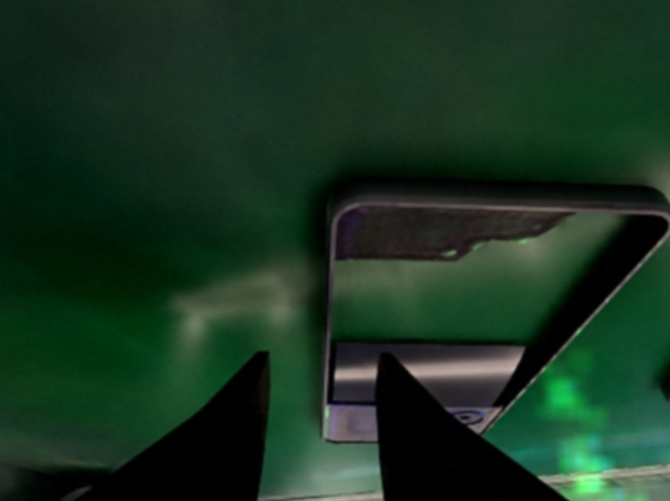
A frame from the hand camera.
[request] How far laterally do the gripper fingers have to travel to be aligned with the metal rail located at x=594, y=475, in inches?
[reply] Estimate: 7.0 inches right.
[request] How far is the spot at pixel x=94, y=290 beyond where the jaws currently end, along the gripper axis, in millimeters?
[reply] Looks like 23 millimeters.
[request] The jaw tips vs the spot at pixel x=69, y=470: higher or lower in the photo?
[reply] In the photo, the jaw tips appear higher than the spot at pixel x=69, y=470.
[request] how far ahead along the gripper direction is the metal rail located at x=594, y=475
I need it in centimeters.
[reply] About 10.7 centimeters along the axis.
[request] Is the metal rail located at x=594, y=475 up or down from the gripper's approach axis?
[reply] Move the gripper down.
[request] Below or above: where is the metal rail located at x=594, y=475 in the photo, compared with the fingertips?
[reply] The metal rail located at x=594, y=475 appears below the fingertips in the photo.
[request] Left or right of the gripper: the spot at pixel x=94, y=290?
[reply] That's left.
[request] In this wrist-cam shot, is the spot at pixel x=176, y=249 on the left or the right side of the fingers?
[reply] That's left.
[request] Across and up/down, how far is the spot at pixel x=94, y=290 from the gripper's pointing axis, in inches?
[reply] Shift 2.6 inches left and 0.4 inches up.
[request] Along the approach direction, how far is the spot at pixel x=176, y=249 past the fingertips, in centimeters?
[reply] 1.4 centimeters more.
